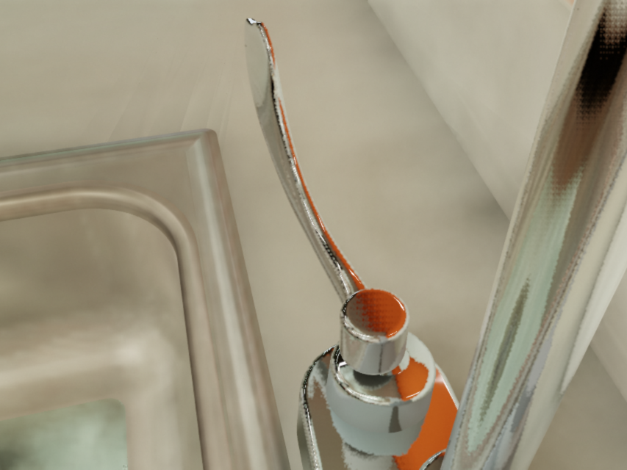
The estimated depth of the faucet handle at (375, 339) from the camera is 17 centimetres.
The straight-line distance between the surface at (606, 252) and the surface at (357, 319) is 10 centimetres.
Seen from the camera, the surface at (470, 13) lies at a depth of 30 centimetres.
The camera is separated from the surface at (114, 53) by 41 centimetres.
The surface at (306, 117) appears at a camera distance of 36 centimetres.
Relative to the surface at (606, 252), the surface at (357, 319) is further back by 10 centimetres.
